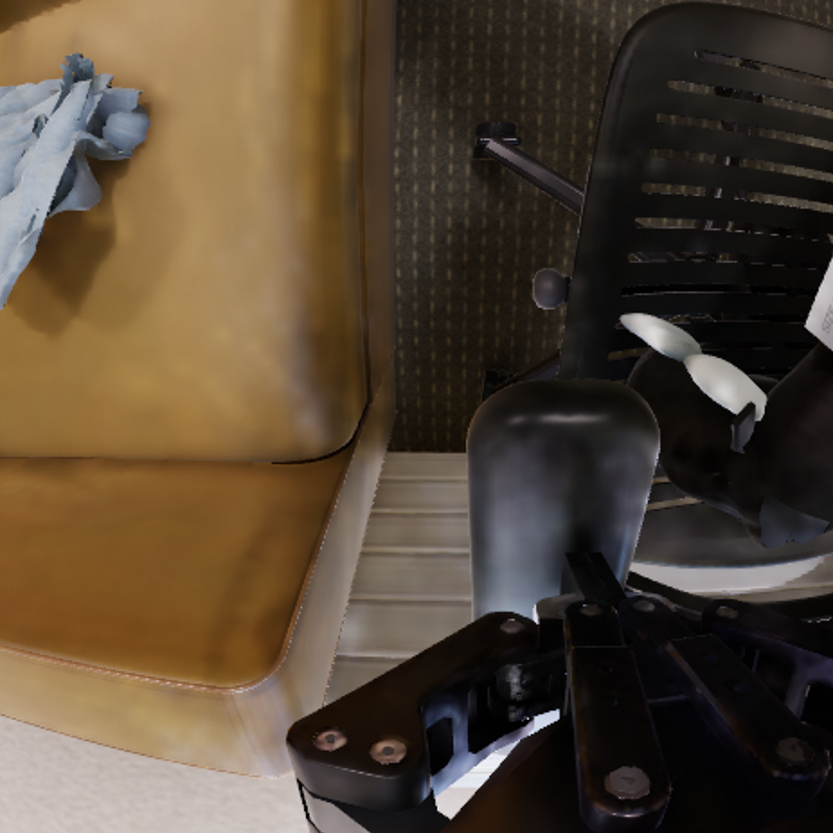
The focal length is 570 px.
Q: how much do we shift the wrist sideways to center the fingers on the spot at pixel (734,69)
A. right 0.15 m B. left 0.15 m
A: A
Q: Camera distance of the spot at pixel (159,225)?
A. 1.72 m B. 0.37 m C. 3.73 m D. 0.79 m
A: B
Q: The spot at pixel (159,225) sits on which side of the fingers, left or right?
A. right B. left
A: B
Q: How should the TCP move, along its own three axes, to reach the spot at pixel (276,393)?
A. left 0.20 m, up 0.03 m and forward 0.31 m B. right 0.20 m, down 0.03 m and forward 0.31 m C. left 0.20 m, down 0.03 m and forward 0.31 m D. right 0.20 m, up 0.03 m and forward 0.31 m
A: A
Q: Measured only along the gripper's pointing direction, how far away from the fingertips is the spot at pixel (734,69)?
A. 0.20 m B. 0.31 m
A: A
